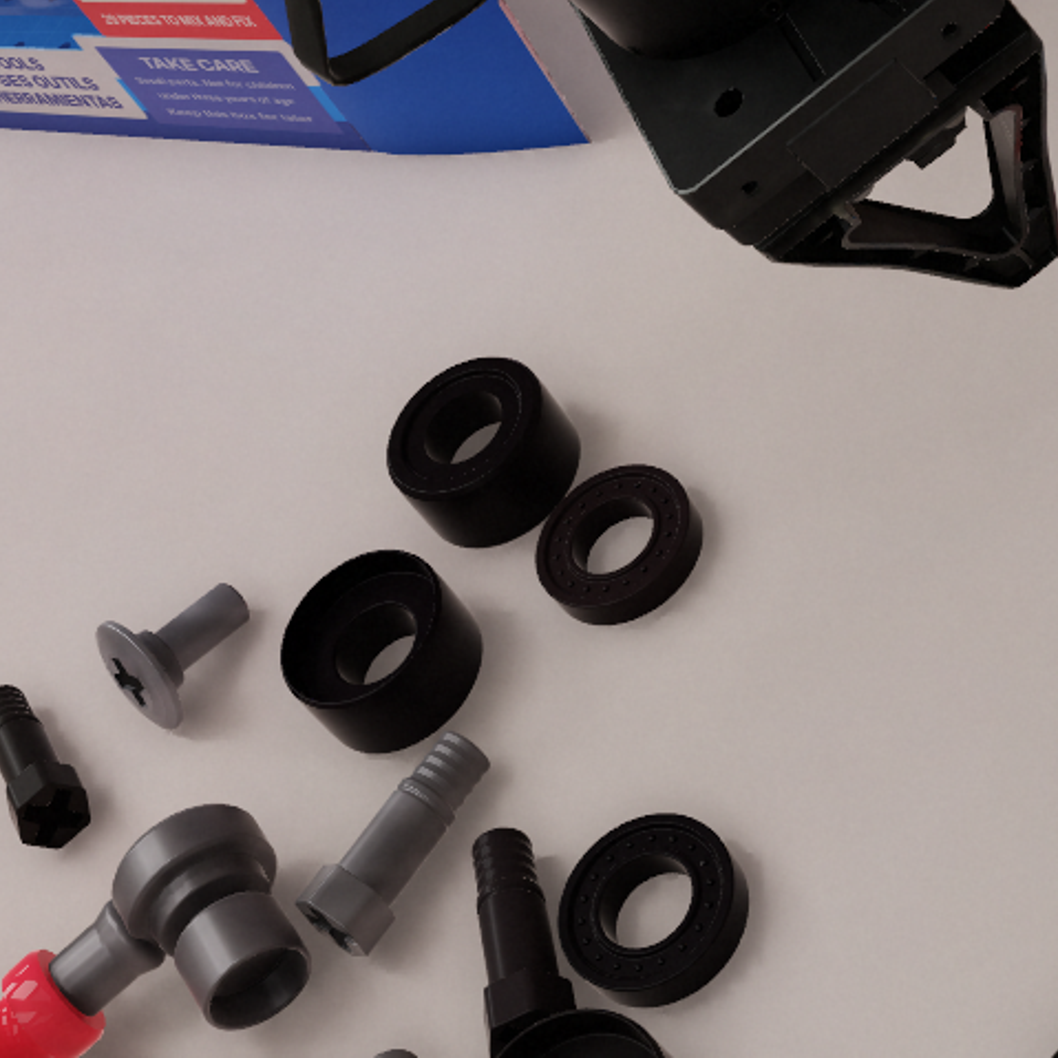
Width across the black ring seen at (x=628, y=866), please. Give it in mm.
around 40 mm

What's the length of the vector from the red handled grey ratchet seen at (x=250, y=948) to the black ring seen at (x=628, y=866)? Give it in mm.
around 86 mm

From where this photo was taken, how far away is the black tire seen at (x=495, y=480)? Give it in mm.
around 644 mm

